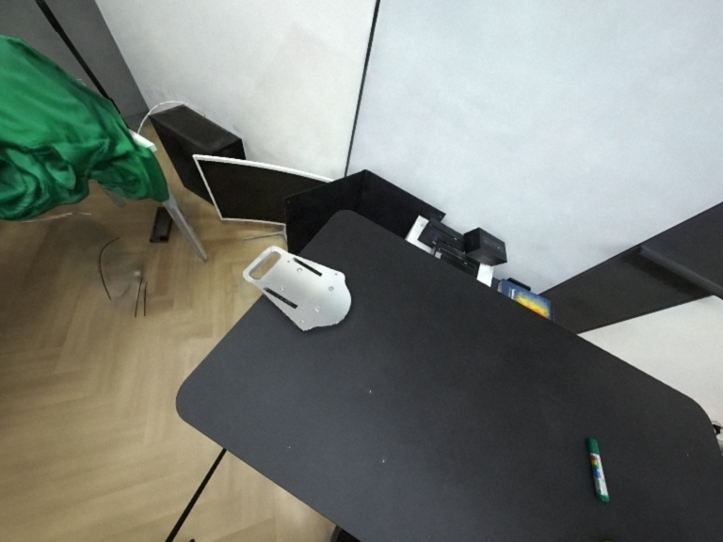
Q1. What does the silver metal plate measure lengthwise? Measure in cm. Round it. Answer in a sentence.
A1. The length of the silver metal plate is about 29 cm.

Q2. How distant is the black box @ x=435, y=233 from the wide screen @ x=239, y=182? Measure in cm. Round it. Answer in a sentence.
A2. A string stretched from the wide screen @ x=239, y=182 to the black box @ x=435, y=233 would measure 104 cm.

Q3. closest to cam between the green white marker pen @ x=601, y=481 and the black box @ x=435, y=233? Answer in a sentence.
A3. When the green white marker pen @ x=601, y=481 and the black box @ x=435, y=233 are compared by distance to the camera, the closer is the green white marker pen.

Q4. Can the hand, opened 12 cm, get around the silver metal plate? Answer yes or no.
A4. No

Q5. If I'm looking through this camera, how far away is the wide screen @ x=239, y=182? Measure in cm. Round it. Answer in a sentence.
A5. The distance from the camera to the wide screen @ x=239, y=182 is 126 cm.

